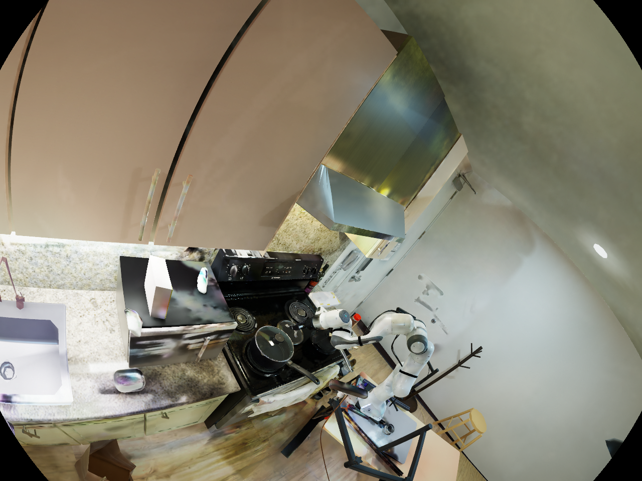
The front-to-back separation from the shiny rounded container near (128,381) back to the spot at (333,395) is 1.58 meters.
Comparing the spot at (333,16) with the glass lid near (269,339), the object at greater depth is the glass lid near (269,339).
The range from the camera to the dish towel near (263,405) is 1.00 meters.
In this image, the depth of the spot at (63,212) is roughly 0.35 meters.
The z-distance from the camera to the spot at (447,473) is 1.08 meters.
The distance between the lens and the spot at (302,296) is 1.72 meters.
The camera sees the spot at (138,149) at a depth of 0.41 meters.
